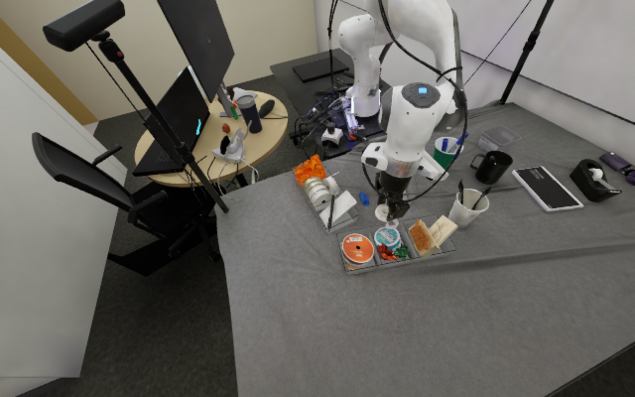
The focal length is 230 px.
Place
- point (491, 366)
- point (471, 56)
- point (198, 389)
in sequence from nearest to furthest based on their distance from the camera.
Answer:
point (491, 366), point (198, 389), point (471, 56)

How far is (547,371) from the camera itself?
522 mm

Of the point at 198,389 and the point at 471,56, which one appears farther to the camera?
the point at 471,56

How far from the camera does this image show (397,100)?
429 millimetres

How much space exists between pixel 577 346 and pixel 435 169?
0.552m

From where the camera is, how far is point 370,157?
0.529m

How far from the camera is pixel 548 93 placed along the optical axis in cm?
101.5

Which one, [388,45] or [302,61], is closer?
[388,45]

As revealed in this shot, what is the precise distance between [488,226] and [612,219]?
1.248ft

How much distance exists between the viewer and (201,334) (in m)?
1.300

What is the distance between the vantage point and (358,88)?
1036 millimetres

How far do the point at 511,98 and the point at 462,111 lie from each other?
1021 mm

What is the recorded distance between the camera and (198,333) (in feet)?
4.280

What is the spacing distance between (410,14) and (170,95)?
1.067 metres

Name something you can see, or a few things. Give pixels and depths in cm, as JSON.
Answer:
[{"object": "white rectangular block", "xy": [344, 199], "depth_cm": 80.8}, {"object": "chair", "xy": [178, 208], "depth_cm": 130.0}, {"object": "white cup", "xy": [459, 214], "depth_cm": 71.5}]

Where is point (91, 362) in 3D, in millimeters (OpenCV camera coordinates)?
(-1261, 918, 1267)

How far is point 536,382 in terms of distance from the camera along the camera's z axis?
0.512 metres

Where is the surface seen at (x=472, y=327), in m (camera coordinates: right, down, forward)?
(0.403, 0.333, 0.588)
